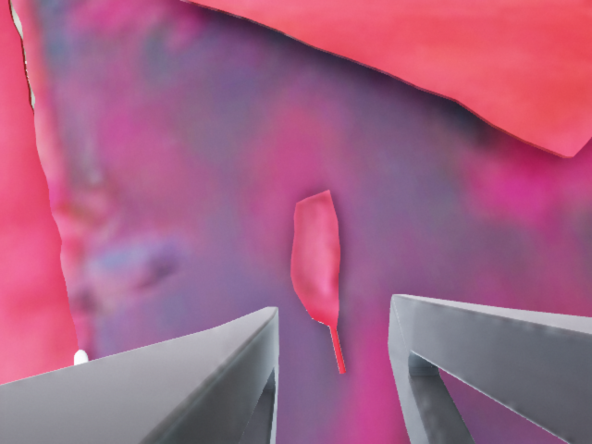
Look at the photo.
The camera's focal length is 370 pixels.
As seen in the photo, which lies farther from the camera: point (267, 418) or point (546, 72)? point (546, 72)
Is the distance from the camera to point (246, 38) smaller than the distance from the camera to point (350, 218)? (Y/N) N
Please tell me the depth of the small red fabric scrap at (314, 271) as seen from the camera. 4.8 inches
Order point (134, 176) and point (342, 344) by distance to the camera: which is closest? point (342, 344)
Can you tell if point (311, 441) is more than 7 inches away from the camera? (Y/N) N
Q: distance between the small red fabric scrap at (314, 271) and point (246, 38)? 4.0 inches
